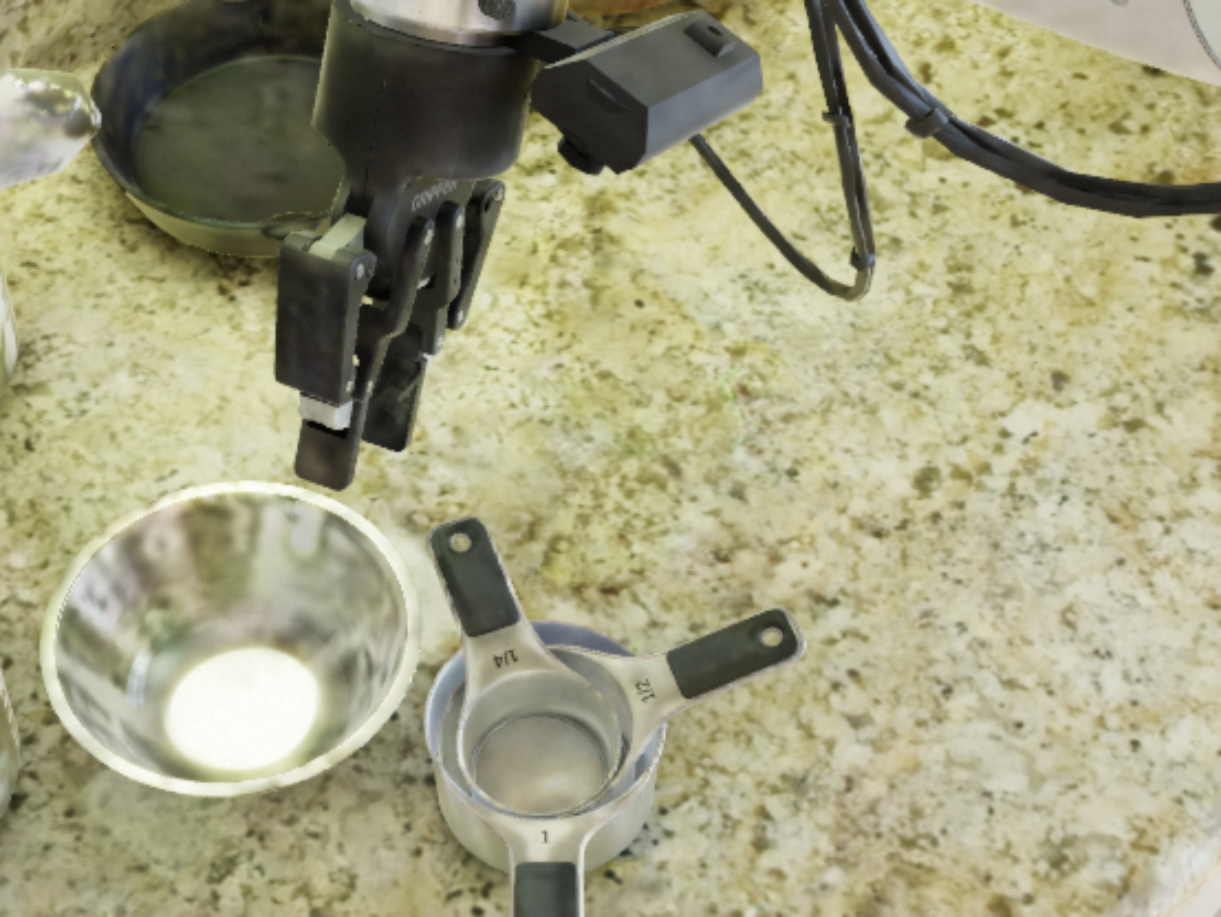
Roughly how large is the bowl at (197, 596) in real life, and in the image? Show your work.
Real span ~ 13.9 cm
Edges: (40, 639), (420, 639)
Apparent span = 420 - 40 = 380 px
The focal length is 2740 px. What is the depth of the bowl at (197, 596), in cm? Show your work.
Distance = focal length * real span / apparent span = 2740 * 13.9 / 380 = 100.2 cm
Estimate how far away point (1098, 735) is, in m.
1.026
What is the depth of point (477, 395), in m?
1.140
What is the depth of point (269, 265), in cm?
119.1
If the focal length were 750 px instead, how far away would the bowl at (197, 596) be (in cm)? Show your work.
Distance = focal length * real span / apparent span = 750 * 13.9 / 380 = 27.4 cm
